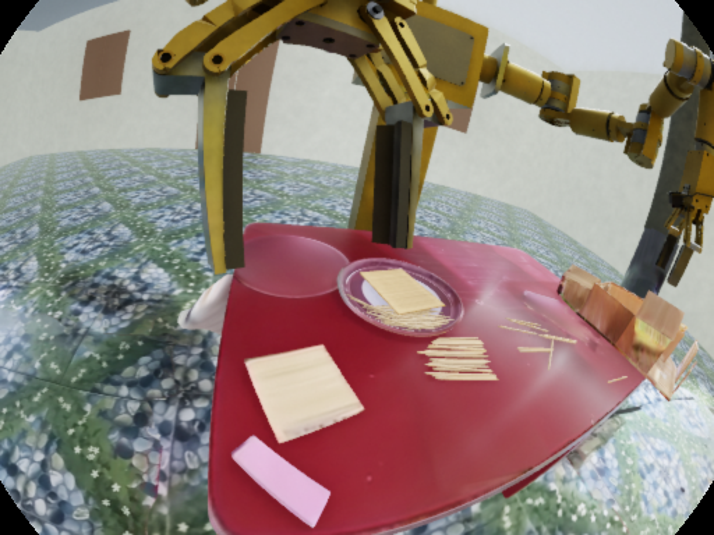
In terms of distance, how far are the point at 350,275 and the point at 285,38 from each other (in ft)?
0.873

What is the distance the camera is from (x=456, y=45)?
0.535 m

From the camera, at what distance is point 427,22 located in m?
0.503

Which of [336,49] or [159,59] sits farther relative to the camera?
[336,49]

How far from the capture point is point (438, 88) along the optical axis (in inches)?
23.49

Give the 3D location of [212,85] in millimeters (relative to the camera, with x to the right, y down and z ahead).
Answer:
(-50, -64, 77)

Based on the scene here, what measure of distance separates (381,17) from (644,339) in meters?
0.488

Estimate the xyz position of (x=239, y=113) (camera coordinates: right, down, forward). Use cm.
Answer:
(-4.2, -5.5, 8.7)

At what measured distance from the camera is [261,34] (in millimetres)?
76

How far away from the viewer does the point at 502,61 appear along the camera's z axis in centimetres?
55.3

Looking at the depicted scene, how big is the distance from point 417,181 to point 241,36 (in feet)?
0.359

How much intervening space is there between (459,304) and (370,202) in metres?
0.478

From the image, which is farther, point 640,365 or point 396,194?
point 640,365

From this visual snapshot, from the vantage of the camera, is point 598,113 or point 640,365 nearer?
point 640,365

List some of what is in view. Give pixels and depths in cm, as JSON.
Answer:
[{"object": "flat tan wooden panel", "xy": [386, 283], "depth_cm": 33.1}, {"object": "wooden model house", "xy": [626, 321], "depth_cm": 28.7}, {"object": "small square tan panel", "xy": [290, 403], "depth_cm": 16.9}, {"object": "pink eraser", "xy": [292, 484], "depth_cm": 11.8}, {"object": "clear round plastic dish", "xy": [353, 287], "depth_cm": 31.6}]

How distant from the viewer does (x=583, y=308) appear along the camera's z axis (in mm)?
362

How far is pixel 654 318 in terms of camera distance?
24.7 centimetres

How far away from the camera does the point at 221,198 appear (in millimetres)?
91
